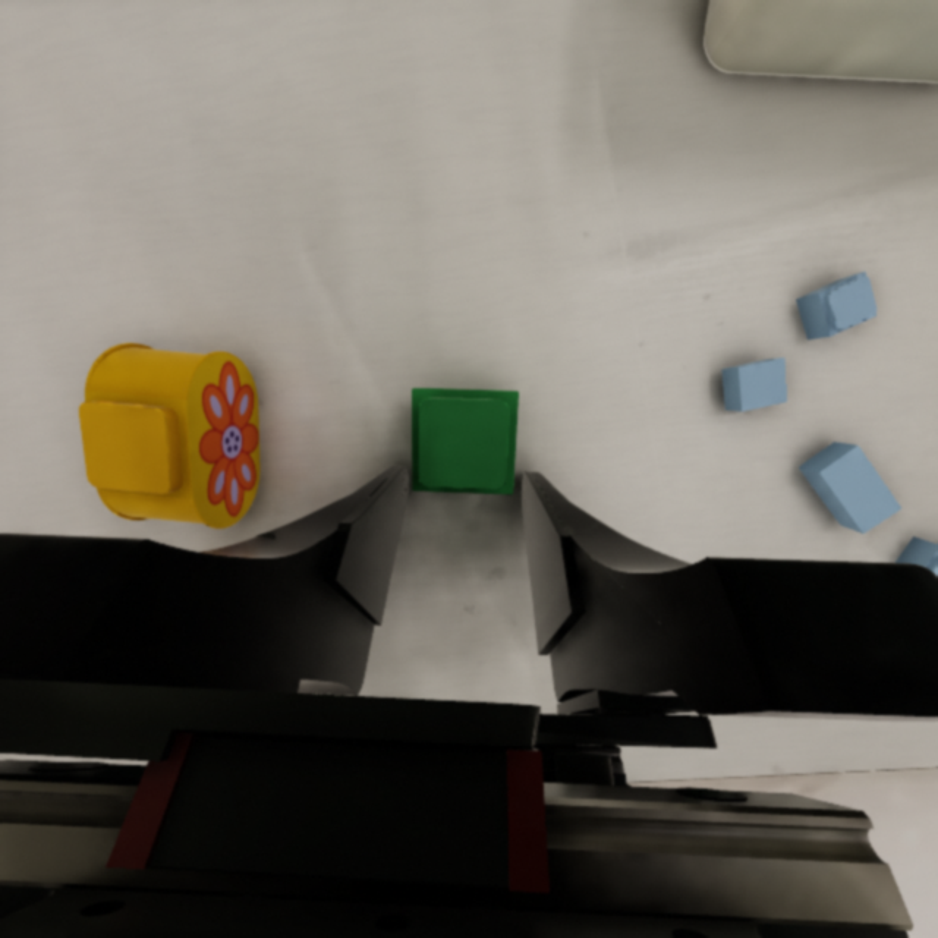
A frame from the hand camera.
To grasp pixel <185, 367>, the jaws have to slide left.
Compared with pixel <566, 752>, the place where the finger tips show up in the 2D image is higher.
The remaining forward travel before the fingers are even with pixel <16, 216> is 7 centimetres.
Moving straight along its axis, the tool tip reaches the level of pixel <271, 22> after 11 centimetres.
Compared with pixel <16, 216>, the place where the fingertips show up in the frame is lower.
